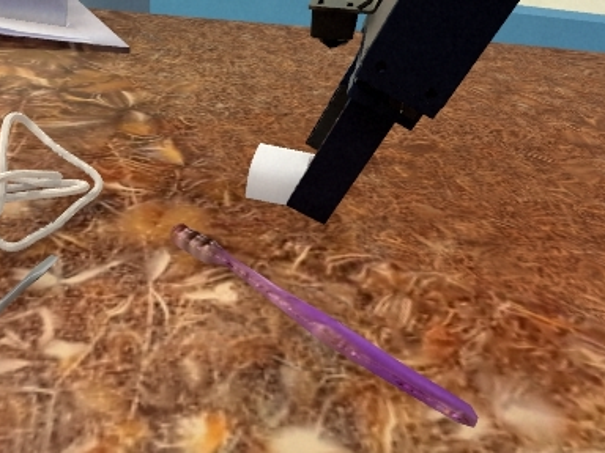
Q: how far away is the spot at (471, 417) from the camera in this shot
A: 26.9 cm.
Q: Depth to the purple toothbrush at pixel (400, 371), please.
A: 28.2 cm.
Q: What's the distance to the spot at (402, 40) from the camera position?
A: 27.3 cm.
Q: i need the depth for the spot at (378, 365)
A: 28.4 cm.
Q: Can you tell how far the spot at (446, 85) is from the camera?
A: 28.2 cm.
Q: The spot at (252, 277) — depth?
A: 31.8 cm.
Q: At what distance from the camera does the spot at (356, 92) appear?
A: 30.1 cm.
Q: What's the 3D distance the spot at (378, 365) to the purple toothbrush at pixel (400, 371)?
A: 1.0 cm.
